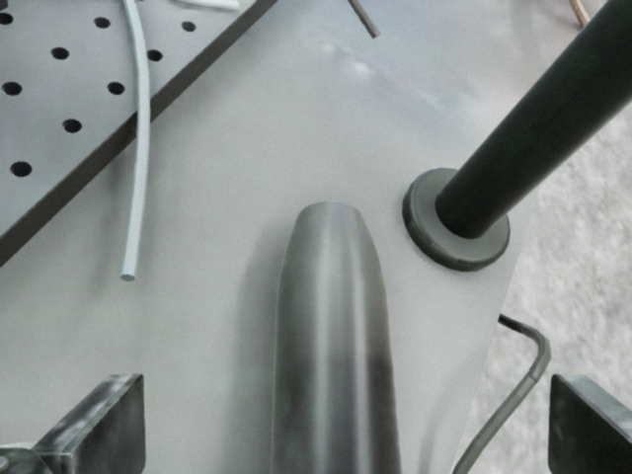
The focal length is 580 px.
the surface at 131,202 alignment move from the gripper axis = 6.8 cm left; 4.2 cm up
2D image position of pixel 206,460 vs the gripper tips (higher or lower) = Lower
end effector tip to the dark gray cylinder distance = 4.7 cm
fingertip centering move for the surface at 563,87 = 7.2 cm right; 7.9 cm up
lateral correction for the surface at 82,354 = Left
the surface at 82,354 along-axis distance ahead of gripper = 4.8 cm
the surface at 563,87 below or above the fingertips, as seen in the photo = Above
